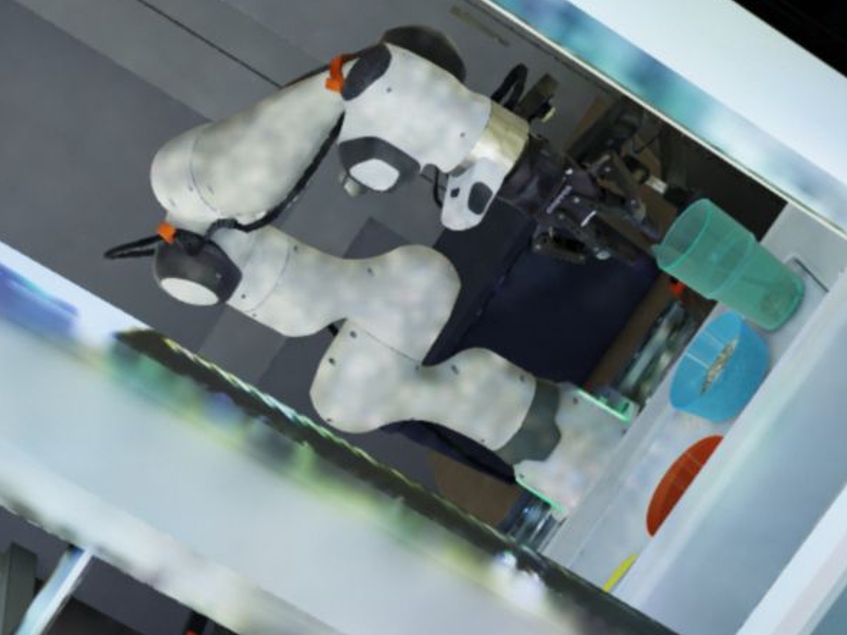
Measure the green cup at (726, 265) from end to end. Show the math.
True size ~ 15.6 cm
Endpoints: (672, 224), (791, 315)
Apparent size = sqrt((791 - 672)**2 + (315 - 224)**2) = 150 px
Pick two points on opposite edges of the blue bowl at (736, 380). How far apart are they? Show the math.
True size ~ 10.8 cm
Endpoints: (692, 414), (750, 327)
Apparent size = sqrt((750 - 692)**2 + (414 - 327)**2) = 105 px
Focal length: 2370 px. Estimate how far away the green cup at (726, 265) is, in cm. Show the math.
Depth = focal length * true size / apparent size = 2370 * 15.6 / 150 = 246.5 cm
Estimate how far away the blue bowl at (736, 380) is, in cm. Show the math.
Depth = focal length * true size / apparent size = 2370 * 10.8 / 105 = 243.8 cm
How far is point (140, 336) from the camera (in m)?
1.64
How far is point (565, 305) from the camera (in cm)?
336.3
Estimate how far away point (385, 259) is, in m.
2.96
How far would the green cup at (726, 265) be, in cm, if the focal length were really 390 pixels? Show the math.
Depth = focal length * true size / apparent size = 390 * 15.6 / 150 = 40.6 cm
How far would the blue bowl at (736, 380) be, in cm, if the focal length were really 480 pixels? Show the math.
Depth = focal length * true size / apparent size = 480 * 10.8 / 105 = 49.4 cm
